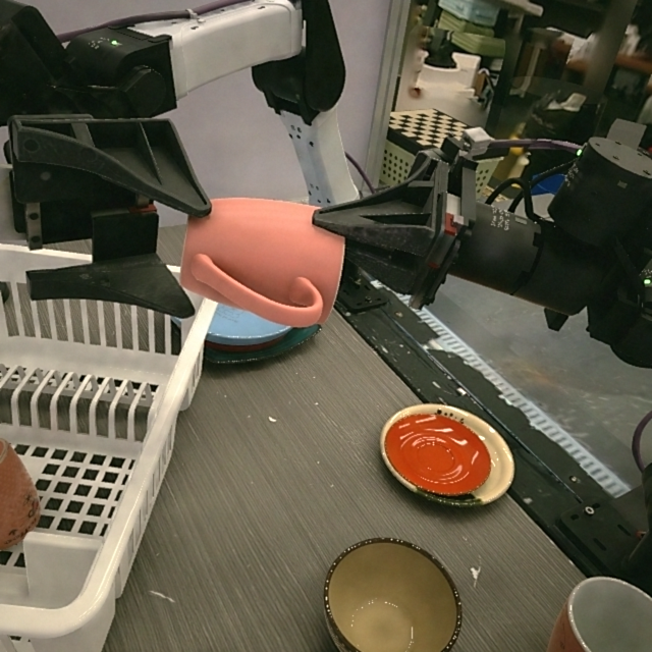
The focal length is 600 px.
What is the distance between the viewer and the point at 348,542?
1.947 ft

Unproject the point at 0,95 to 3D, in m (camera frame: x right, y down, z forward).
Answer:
(-0.227, -0.161, 0.420)

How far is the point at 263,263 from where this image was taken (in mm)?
388

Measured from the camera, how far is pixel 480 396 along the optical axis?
78.9cm

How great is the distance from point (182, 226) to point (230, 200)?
28.10 inches

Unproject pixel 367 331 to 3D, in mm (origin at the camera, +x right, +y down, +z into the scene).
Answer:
(61, 8, 885)

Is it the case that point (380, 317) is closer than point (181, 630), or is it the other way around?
point (181, 630)

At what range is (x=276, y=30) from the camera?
603 mm

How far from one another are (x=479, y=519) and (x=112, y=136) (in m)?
0.51

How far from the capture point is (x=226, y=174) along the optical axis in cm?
114.8

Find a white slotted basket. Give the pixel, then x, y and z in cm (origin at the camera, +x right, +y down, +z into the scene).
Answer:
(61, 573), at (-20.2, 18.9, 46.2)

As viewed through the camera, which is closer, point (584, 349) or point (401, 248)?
point (401, 248)

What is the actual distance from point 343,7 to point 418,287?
0.86 m

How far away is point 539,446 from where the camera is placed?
0.73 meters

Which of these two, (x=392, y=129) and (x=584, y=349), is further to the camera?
(x=392, y=129)

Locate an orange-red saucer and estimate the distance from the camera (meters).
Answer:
(445, 444), 0.701 meters

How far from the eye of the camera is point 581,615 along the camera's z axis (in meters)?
0.50

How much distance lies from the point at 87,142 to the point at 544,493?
57.7cm

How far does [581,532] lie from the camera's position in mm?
622
